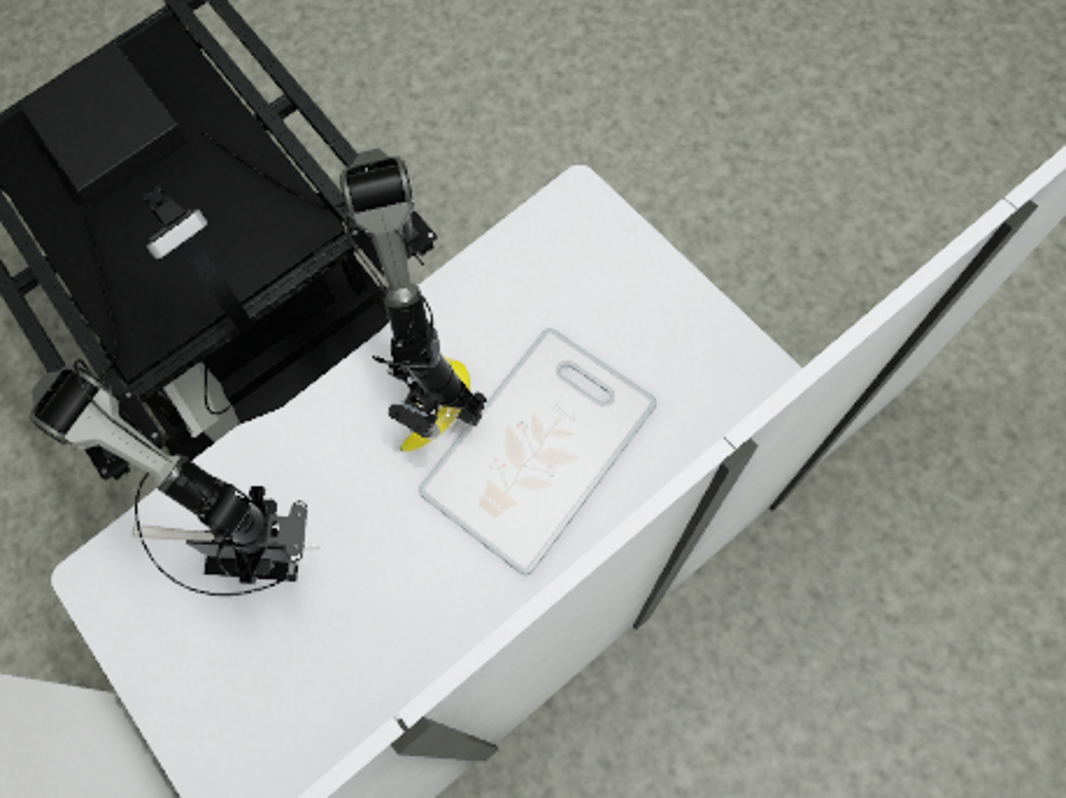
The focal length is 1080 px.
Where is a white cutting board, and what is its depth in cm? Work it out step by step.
Pixel: (522, 510)
Edges: (472, 534), (602, 360)
Size in the image = sqrt((602 - 472)**2 + (534 - 360)**2) = 217 px
Real size ~ 36.7 cm
Distance from the camera = focal length * real size / size in the image = 1080 * 36.7 / 217 = 182.7 cm
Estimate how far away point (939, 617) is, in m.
2.292
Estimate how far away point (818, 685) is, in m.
2.272
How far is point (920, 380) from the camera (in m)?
2.496
